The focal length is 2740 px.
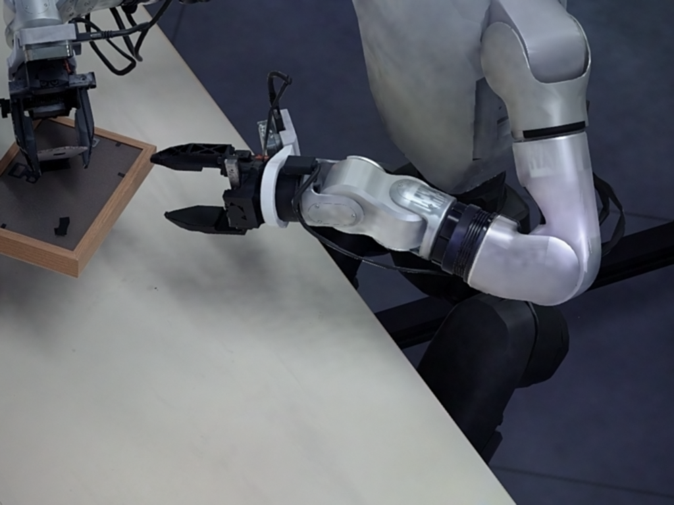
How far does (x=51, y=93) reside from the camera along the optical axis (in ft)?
8.12

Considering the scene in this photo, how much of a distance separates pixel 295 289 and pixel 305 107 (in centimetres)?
136.6

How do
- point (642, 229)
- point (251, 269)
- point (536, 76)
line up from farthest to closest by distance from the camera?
point (642, 229), point (251, 269), point (536, 76)

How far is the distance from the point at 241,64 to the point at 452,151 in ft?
4.75

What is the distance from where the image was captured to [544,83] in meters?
2.35

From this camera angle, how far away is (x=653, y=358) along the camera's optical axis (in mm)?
3603

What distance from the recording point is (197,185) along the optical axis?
8.688ft

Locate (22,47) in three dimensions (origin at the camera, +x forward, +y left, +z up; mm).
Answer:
(2452, 281, 183)

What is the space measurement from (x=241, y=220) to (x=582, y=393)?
1192 millimetres

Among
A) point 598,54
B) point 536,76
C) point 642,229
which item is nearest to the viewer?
point 536,76

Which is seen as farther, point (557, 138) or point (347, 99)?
point (347, 99)

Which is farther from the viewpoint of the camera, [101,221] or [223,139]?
[223,139]

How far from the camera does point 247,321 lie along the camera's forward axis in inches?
99.37

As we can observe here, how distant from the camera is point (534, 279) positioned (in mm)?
2381

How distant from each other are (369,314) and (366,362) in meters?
0.06

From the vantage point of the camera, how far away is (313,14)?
13.288 feet

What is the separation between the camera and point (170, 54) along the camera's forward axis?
109.53 inches

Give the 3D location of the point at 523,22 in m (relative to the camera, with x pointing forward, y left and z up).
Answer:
(2.364, -0.161, 0.199)

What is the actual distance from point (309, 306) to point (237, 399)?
137mm

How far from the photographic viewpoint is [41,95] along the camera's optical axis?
2.48 m

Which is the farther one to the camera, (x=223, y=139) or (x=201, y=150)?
(x=223, y=139)

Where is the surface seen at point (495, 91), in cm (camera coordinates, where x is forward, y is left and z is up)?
(239.0, -13.9, 14.1)

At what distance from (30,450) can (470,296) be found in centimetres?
52.3
